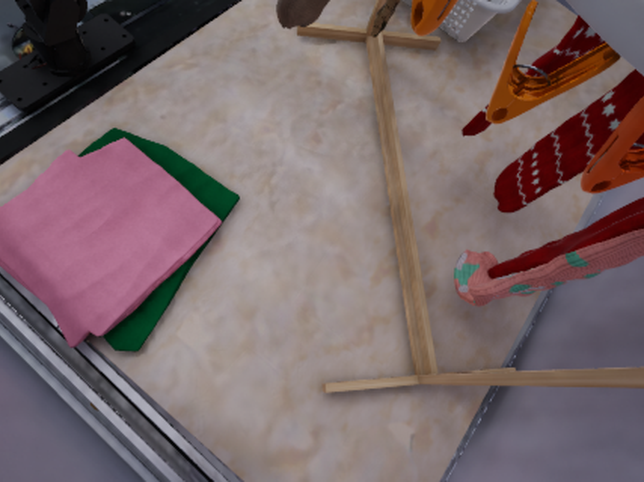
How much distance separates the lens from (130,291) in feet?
1.508

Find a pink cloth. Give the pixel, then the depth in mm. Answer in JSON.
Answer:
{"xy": [118, 216], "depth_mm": 496}

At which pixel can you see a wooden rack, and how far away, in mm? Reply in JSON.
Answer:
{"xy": [423, 356], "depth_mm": 515}

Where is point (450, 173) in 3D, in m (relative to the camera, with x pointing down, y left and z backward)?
(-0.113, -0.215, -0.664)

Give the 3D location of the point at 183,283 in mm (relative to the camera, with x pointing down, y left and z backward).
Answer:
(57, 185, -508)

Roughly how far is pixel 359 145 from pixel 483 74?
1.044ft

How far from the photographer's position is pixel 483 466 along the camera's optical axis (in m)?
0.474

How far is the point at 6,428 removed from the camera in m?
0.325

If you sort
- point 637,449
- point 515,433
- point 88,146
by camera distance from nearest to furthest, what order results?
1. point 637,449
2. point 515,433
3. point 88,146

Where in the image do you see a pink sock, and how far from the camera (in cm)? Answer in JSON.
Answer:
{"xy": [477, 265], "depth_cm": 52.0}

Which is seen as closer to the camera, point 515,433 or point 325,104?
point 515,433

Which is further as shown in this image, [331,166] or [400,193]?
[331,166]

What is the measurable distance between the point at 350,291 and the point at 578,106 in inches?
24.32

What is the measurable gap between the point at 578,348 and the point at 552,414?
9.5cm

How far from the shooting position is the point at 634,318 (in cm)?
45.1

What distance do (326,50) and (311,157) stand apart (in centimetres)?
22.5

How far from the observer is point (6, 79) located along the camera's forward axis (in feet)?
1.727

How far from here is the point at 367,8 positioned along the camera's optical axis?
2.472ft

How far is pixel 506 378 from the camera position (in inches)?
13.74

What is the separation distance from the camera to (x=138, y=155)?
0.524 meters
